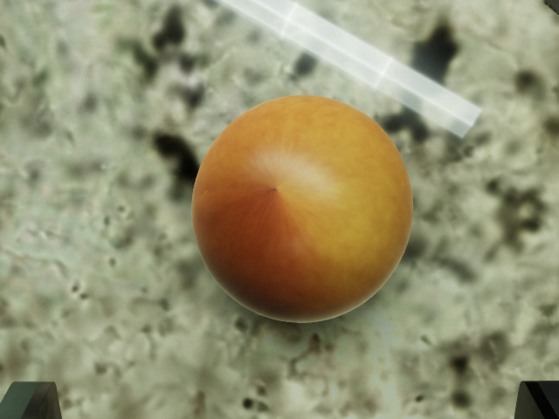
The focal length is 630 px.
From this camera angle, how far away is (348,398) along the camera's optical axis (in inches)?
7.76

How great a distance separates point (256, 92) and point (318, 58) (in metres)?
0.023

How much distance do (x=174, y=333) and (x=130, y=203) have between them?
1.72 inches

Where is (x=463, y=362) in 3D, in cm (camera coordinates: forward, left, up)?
(19.7, -5.8, -4.8)

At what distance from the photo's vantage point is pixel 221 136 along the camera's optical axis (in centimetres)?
16.6

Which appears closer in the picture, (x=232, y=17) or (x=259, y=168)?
(x=259, y=168)

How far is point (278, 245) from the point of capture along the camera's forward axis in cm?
14.9

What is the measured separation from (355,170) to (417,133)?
0.059 metres

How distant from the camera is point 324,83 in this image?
0.665 feet

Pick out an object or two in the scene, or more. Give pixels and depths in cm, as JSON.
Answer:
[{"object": "round orange fruit", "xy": [282, 223], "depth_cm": 14.8}]

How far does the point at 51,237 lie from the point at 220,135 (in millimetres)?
73

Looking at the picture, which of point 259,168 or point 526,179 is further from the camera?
point 526,179

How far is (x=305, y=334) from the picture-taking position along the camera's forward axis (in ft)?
0.652

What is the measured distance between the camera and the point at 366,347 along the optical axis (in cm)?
19.8

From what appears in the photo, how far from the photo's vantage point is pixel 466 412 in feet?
0.643

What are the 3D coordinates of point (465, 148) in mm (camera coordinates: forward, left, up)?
(200, -59, 19)

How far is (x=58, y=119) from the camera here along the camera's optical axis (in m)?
0.204
